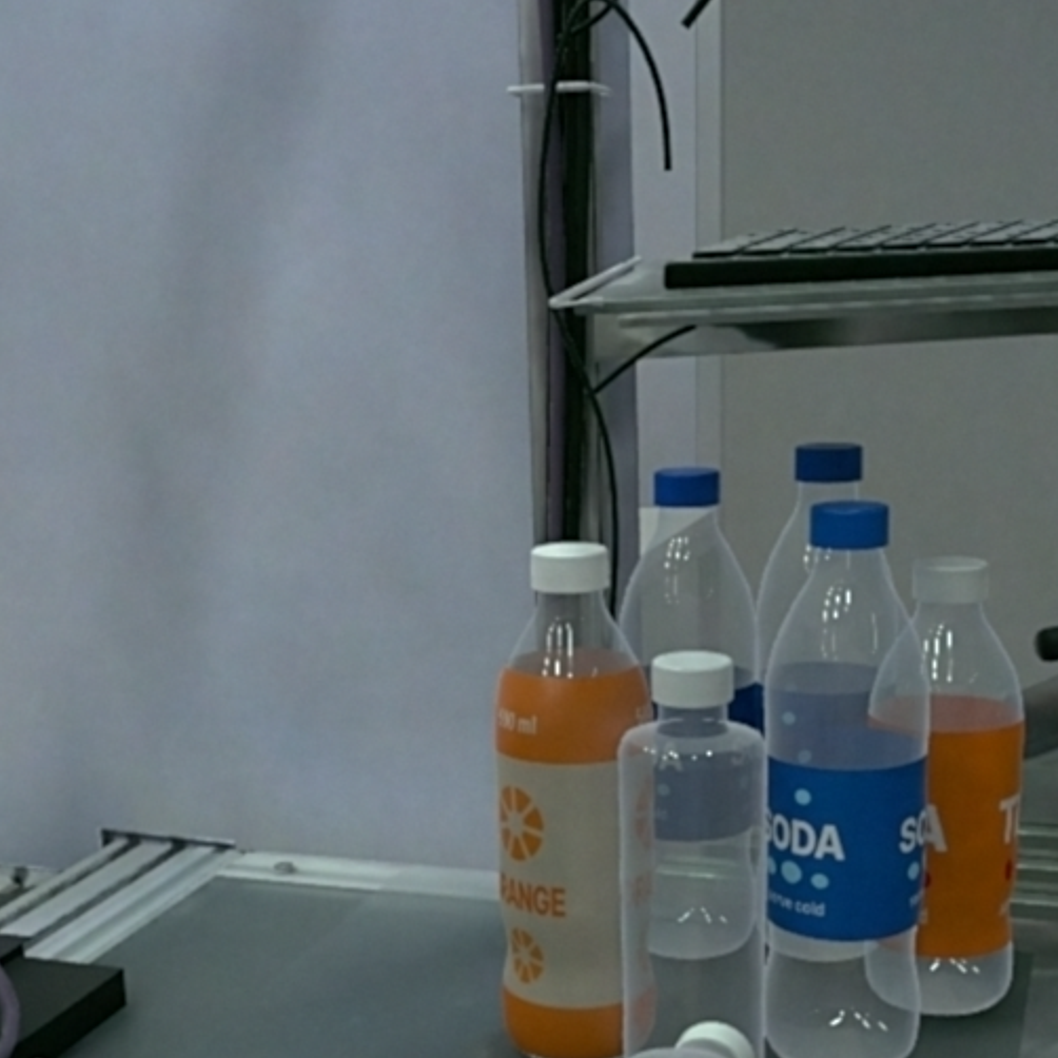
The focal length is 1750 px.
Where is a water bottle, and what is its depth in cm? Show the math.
Position in the image: (669, 974)
Opposite edges: (621, 896), (767, 896)
Apparent span = 767 - 621 = 146 px
Physical span ≈ 5.5 cm
Distance = focal length * physical span / apparent span = 1750 * 5.5 / 146 = 65.9 cm
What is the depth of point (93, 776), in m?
1.034
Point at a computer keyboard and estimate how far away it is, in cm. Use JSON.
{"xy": [957, 241], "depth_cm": 68.5}
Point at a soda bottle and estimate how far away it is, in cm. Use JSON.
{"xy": [827, 879], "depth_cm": 67.5}
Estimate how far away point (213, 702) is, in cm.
99.5
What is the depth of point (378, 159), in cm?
88.4
